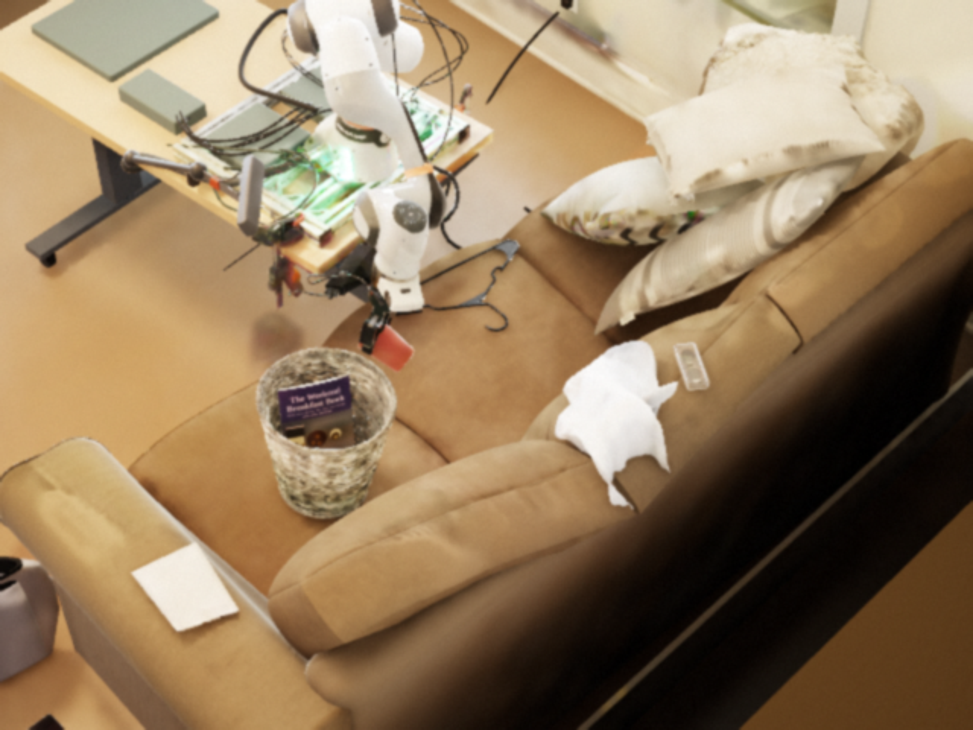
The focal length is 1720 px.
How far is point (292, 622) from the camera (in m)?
3.004
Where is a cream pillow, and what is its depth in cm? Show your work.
Position in the image: (806, 110)
Endpoints: (658, 156), (854, 104)
Apparent size = sqrt((854 - 658)^2 + (156 - 104)^2) = 203 px
Physical size ≈ 44.7 cm
Distance from the camera = focal length * physical size / apparent size = 1720 * 44.7 / 203 = 378.7 cm
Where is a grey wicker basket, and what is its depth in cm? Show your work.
Position in the image: (332, 475)
Endpoints: (267, 447), (394, 413)
Apparent size = sqrt((394 - 267)^2 + (447 - 413)^2) = 131 px
Physical size ≈ 26.6 cm
Distance from the camera = focal length * physical size / apparent size = 1720 * 26.6 / 131 = 349.3 cm
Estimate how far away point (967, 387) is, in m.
4.284
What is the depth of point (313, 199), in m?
3.796
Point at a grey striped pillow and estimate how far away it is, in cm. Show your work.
Position in the image: (645, 289)
Endpoints: (597, 321), (861, 164)
Apparent size = sqrt((861 - 597)^2 + (321 - 164)^2) = 307 px
Physical size ≈ 68.4 cm
Distance from the camera = focal length * physical size / apparent size = 1720 * 68.4 / 307 = 383.2 cm
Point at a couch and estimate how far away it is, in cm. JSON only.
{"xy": [370, 589], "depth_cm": 291.0}
